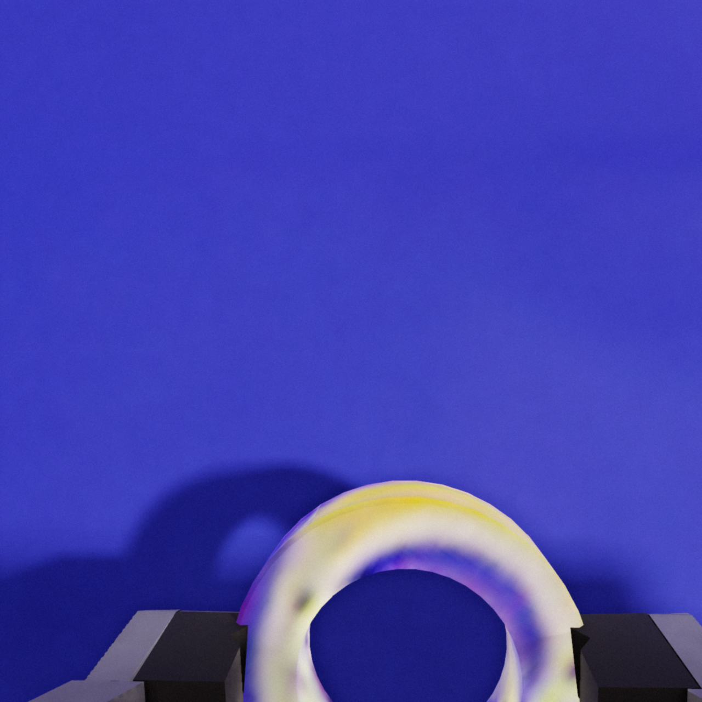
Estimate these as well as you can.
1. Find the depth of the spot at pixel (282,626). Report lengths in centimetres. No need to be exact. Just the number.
8
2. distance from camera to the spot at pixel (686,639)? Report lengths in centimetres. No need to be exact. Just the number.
7
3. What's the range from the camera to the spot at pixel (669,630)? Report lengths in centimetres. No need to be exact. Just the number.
8
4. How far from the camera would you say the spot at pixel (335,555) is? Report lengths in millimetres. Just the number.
80
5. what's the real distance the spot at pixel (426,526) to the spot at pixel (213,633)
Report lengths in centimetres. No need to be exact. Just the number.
3
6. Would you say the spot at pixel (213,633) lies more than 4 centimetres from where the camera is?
yes
